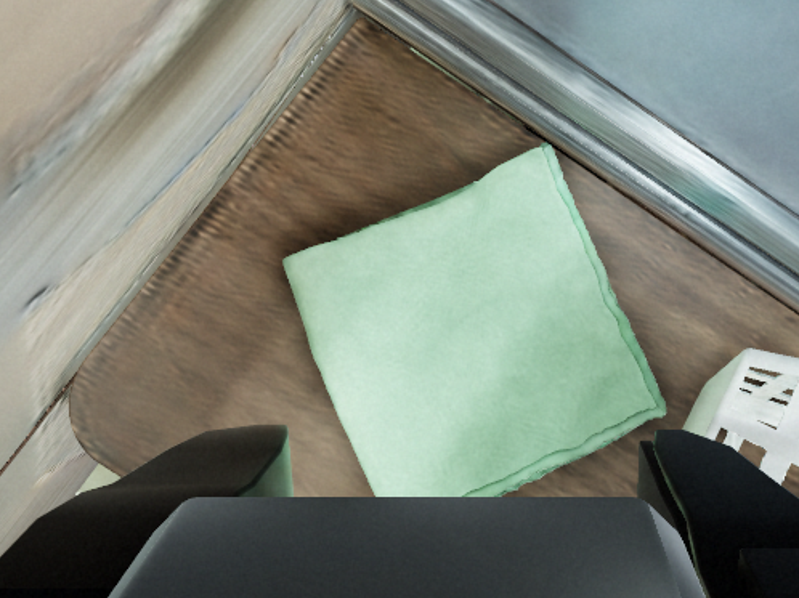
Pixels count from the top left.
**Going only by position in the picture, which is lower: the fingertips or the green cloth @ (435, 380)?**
The fingertips

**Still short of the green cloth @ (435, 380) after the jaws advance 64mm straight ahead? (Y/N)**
Y

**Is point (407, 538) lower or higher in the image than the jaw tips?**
Lower

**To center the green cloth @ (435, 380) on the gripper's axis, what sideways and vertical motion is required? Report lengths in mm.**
Left: 14mm, then down: 43mm

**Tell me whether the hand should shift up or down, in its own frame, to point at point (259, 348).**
Down

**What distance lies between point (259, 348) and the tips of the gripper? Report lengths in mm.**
139mm

